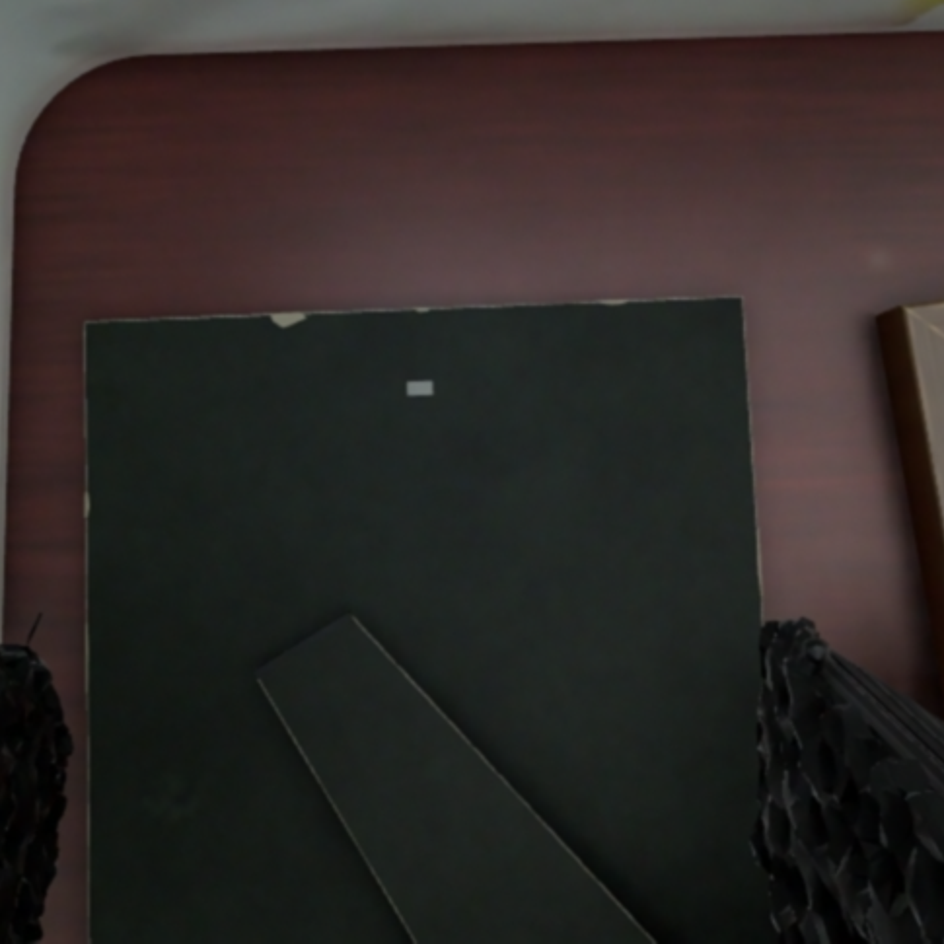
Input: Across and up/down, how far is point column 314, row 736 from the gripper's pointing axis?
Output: You'd move 30mm left and 190mm down.
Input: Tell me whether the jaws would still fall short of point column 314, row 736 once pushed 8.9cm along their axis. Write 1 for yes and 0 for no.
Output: 1
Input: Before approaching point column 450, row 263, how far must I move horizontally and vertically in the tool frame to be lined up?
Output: Move 10mm right and 76mm down.
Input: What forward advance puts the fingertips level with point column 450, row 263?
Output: Estimated 274mm.
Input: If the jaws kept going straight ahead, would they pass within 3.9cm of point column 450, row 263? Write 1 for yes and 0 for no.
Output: 0
